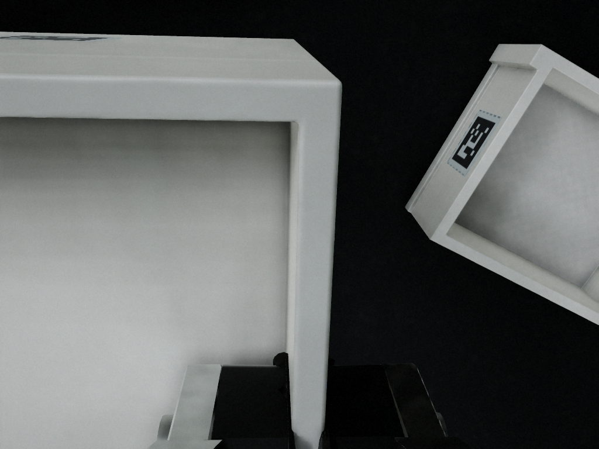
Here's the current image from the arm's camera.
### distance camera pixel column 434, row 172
245 mm.

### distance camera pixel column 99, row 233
80 mm.

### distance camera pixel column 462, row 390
291 mm.

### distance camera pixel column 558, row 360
287 mm.

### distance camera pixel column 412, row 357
284 mm.

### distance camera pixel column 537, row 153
247 mm.

